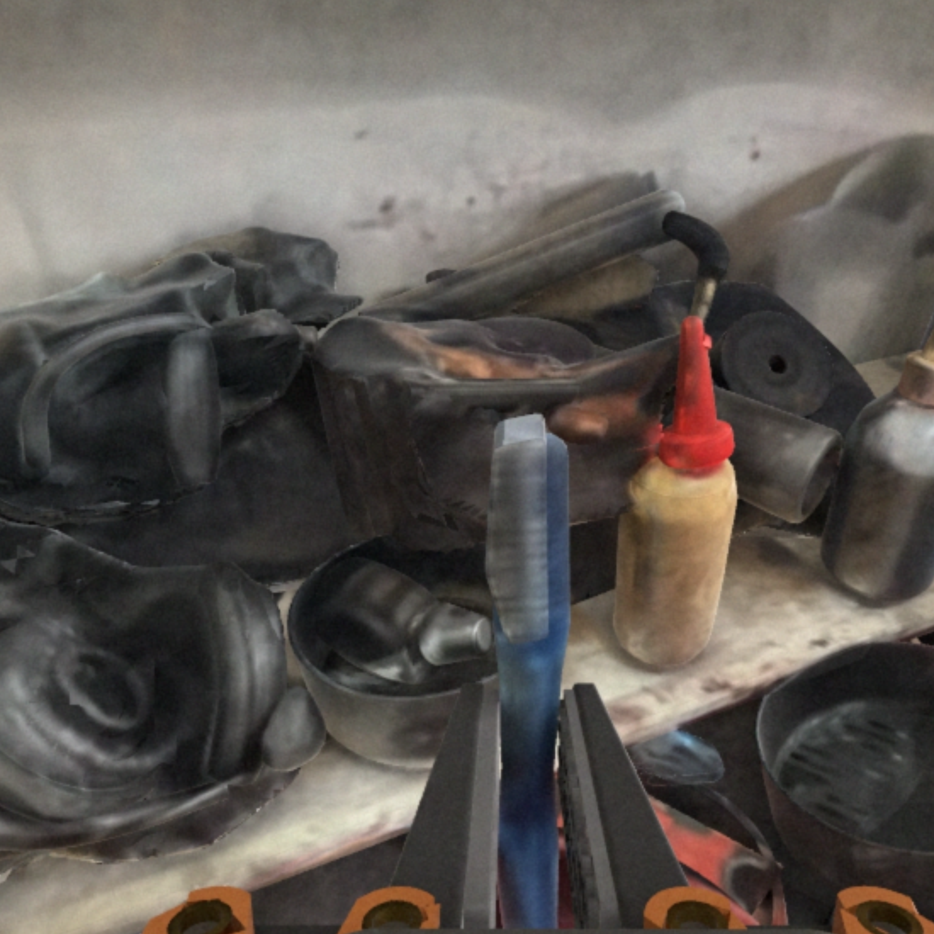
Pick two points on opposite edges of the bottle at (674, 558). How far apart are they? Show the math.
Actual size ~ 3.8 cm
Opposite edges: (618, 549), (724, 567)
Size in pixels = sqrt((724 - 618)**2 + (567 - 549)**2) = 108 px
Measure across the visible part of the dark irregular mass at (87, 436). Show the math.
Actual size ~ 8.1 cm
Opposite edges: (43, 299), (115, 521)
Size in pixels = sqrt((115 - 43)**2 + (521 - 299)**2) = 233 px
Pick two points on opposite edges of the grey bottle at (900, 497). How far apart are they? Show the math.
Actual size ~ 8.1 cm
Opposite edges: (876, 599), (923, 404)
Size in pixels = sqrt((923 - 876)**2 + (599 - 404)**2) = 201 px
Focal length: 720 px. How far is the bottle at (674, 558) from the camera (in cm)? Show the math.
Distance from the camera = focal length * actual size / size in pixels = 720 * 3.8 / 108 = 25.3 cm
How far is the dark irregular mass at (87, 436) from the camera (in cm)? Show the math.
Distance from the camera = focal length * actual size / size in pixels = 720 * 8.1 / 233 = 25.0 cm
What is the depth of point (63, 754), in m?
0.181
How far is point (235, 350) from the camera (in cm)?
25.1
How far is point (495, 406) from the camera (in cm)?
23.9
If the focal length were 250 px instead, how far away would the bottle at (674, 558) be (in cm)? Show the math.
Distance from the camera = focal length * actual size / size in pixels = 250 * 3.8 / 108 = 8.8 cm
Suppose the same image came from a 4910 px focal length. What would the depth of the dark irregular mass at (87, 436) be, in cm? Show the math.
Distance from the camera = focal length * actual size / size in pixels = 4910 * 8.1 / 233 = 170.7 cm
